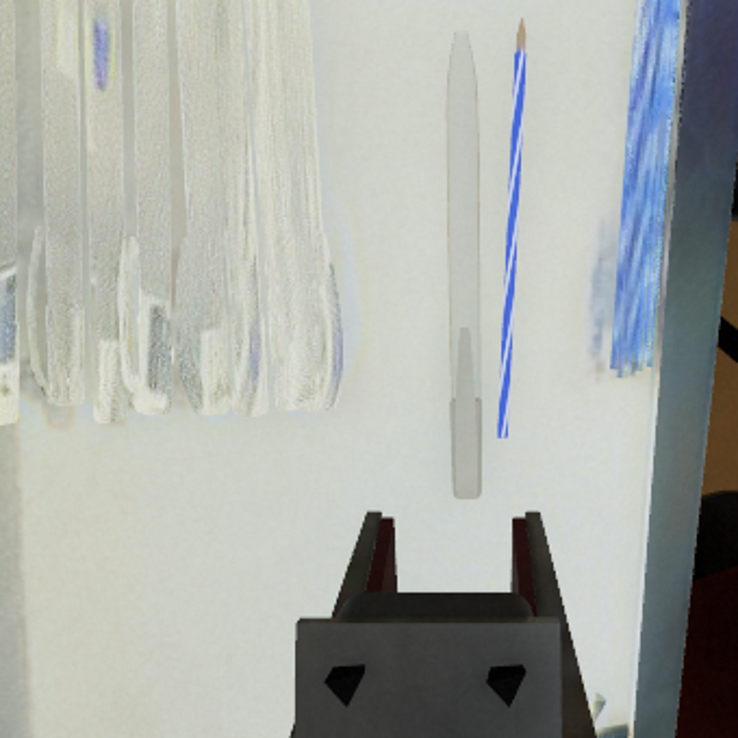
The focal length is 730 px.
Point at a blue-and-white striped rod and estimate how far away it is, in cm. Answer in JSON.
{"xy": [502, 391], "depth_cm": 20.8}
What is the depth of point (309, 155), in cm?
19.4
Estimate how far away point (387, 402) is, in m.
0.212
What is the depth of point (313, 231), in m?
0.197
